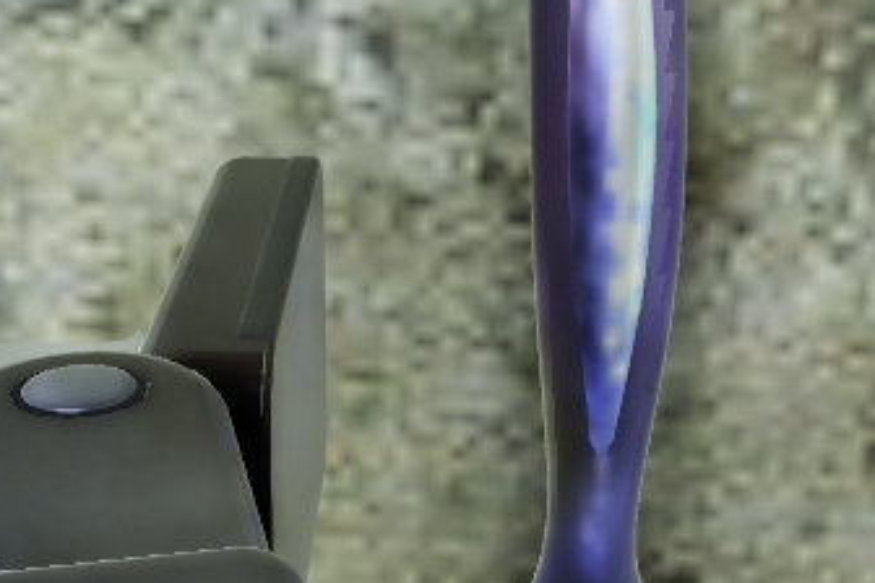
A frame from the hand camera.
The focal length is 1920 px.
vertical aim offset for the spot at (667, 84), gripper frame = Up: 0.009 meters.
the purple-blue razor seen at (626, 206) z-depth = 0.145 meters.
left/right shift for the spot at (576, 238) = Left: 0.003 meters.
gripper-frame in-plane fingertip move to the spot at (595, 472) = Left: 0.001 meters, down: 0.022 meters.
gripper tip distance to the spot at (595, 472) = 0.031 meters.
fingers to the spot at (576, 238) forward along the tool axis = 0.020 meters.
